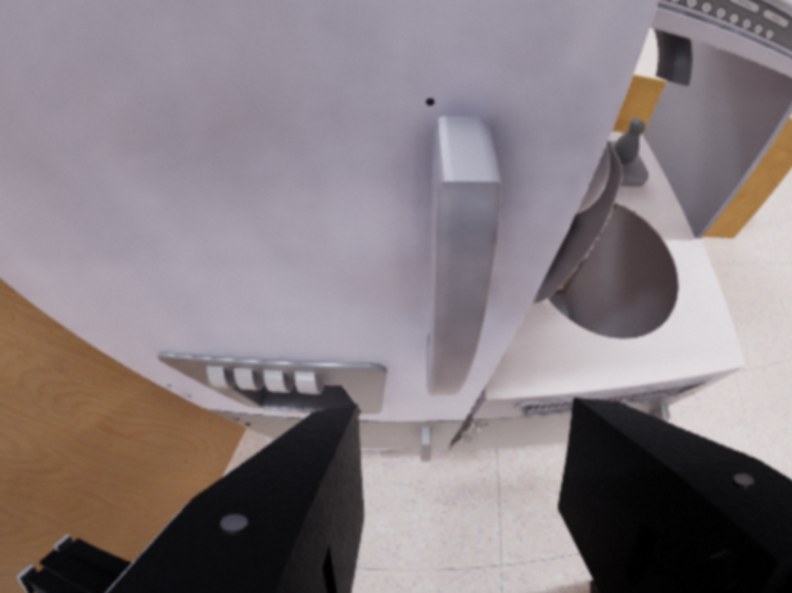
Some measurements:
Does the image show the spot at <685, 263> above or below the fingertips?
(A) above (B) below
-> (A)
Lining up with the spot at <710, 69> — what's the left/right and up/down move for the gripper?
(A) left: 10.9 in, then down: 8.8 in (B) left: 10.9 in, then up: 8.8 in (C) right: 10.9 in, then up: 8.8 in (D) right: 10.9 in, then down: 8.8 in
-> (C)
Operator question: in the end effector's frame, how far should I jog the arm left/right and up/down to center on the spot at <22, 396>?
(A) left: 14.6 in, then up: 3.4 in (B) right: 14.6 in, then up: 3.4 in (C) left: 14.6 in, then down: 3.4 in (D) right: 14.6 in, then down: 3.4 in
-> (C)
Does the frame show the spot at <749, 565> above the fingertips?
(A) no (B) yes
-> (A)
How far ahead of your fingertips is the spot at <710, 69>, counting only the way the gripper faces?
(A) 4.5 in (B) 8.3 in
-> (B)
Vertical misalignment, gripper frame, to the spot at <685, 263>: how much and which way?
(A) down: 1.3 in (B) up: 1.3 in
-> (B)
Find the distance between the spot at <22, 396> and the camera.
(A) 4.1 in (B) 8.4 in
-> (B)
